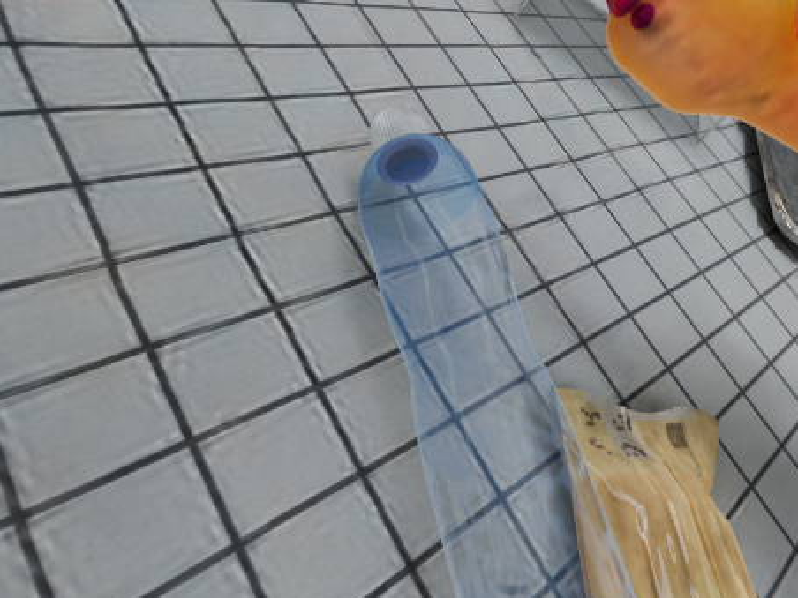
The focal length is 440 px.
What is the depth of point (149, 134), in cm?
19.5
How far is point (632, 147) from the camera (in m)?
0.358
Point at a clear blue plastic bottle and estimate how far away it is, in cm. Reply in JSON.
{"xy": [539, 519], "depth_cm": 12.8}
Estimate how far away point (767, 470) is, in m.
0.257
